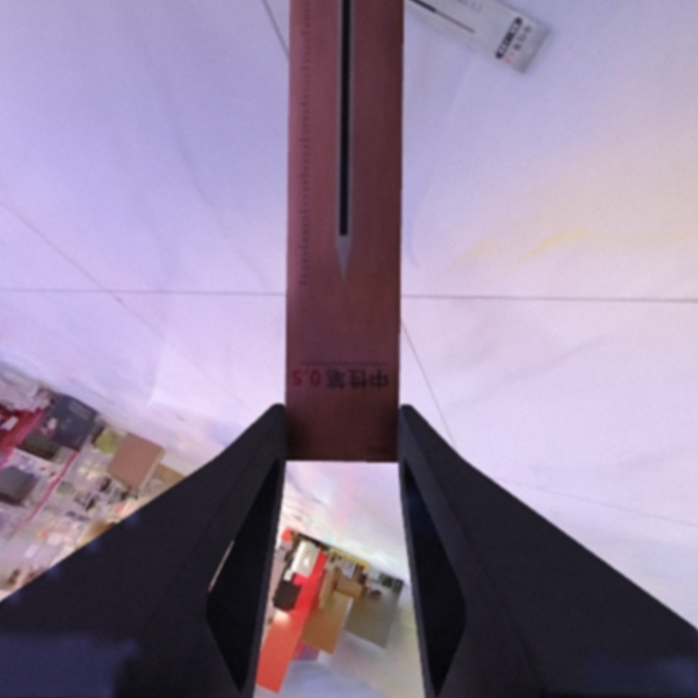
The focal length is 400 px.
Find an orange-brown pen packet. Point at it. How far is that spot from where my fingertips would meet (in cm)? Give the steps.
Where the fingertips would meet: pixel (342, 420), depth: about 11.6 cm
Orange-brown pen packet: pixel (360, 35), depth: about 11.5 cm
Forward = object depth - fingertip depth = 11.5 - 11.6 = -0.1 cm
Right of the fingertips: about 0.5 cm
Down from the fingertips: about -11.0 cm
Straight-line distance = sqrt(forward^2 + right^2 + down^2) = sqrt((-0.1)^2 + 0.5^2 + (-11.0)^2) = 11.0 cm
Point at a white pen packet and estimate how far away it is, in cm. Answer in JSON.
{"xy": [504, 26], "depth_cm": 30.3}
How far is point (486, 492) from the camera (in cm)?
6.6
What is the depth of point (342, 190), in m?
0.115
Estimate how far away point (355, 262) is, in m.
0.115
